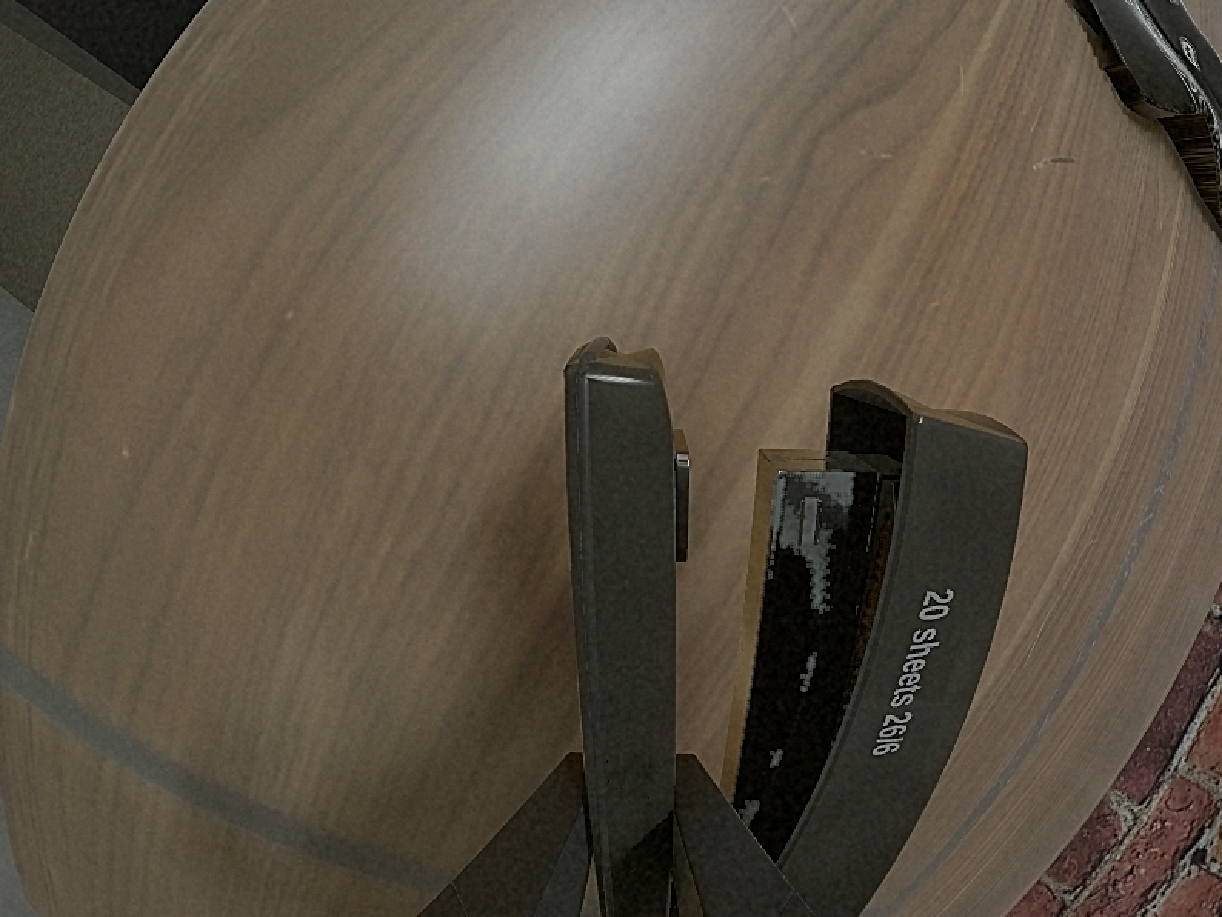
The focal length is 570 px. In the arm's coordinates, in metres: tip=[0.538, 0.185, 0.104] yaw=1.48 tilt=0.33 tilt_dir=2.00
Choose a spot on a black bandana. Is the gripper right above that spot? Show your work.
Black bandana: at (1151, 66)
Spot straight below the gripper: (630, 742)
Error right in the picture ≈ 0.293 m
Error up in the picture ≈ 0.238 m
Picture right, in the arm's axes = (cos(yaw), sin(yaw)) = (cos(1.48), sin(1.48)) = (0.091, 0.996)
Picture up, in the arm's axes = (-sin(yaw), cos(yaw)) = (-0.996, 0.091)
Move = error right × picture right + error up × picture up = 0.293 × (0.091, 0.996) + 0.238 × (-0.996, 0.091) = (-0.210, 0.313) m
Target = tip + move = (0.538, 0.185) + (-0.210, 0.313) = (0.328, 0.498) m
Length of the move = √((-0.210)² + 0.313²) = 0.377 m
Lined up (within 0.02 m)? 0.377 ≥ 0.02, so no
